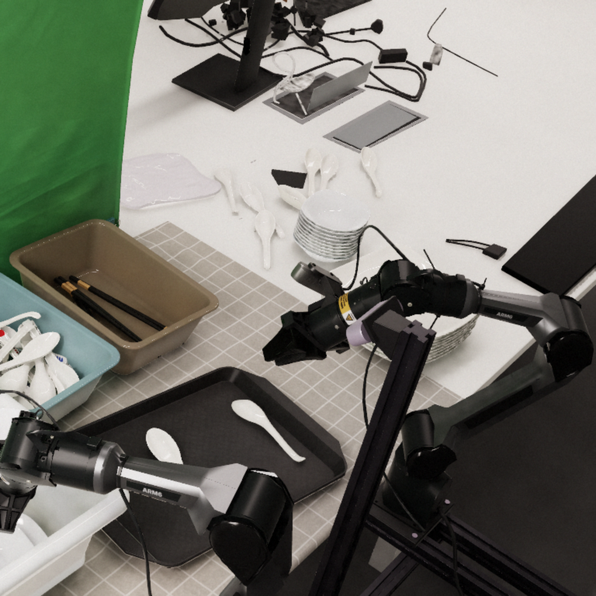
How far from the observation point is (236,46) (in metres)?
3.24

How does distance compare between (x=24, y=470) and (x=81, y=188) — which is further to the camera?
(x=81, y=188)

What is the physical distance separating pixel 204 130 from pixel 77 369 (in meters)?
0.90

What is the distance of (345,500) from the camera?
5.547 ft

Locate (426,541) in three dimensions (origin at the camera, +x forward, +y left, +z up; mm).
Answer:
(2079, -197, -372)

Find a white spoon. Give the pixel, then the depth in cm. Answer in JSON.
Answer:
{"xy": [38, 350], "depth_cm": 211.0}

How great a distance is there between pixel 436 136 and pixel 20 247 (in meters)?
1.19

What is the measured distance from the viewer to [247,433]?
2.15 metres

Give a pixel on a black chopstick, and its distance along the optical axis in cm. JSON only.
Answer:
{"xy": [108, 298], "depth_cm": 232.5}

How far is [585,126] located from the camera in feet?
10.96

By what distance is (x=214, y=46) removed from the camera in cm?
321.1

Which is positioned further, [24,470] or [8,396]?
[8,396]

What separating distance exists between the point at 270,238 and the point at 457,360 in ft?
1.43

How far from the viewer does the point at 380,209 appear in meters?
2.80

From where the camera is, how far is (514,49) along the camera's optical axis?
3.62 metres

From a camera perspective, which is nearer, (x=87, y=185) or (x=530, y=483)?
(x=87, y=185)

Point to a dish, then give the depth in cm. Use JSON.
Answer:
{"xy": [358, 213], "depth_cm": 259.7}

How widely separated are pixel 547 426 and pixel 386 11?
3.878 feet

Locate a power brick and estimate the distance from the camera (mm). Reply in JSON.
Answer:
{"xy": [398, 53], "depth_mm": 3359}

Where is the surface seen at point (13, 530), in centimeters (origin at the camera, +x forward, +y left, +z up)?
(158.9, 33.3, -27.2)

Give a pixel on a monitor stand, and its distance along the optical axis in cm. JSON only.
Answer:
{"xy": [251, 81], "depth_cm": 306.0}

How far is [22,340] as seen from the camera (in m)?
2.14
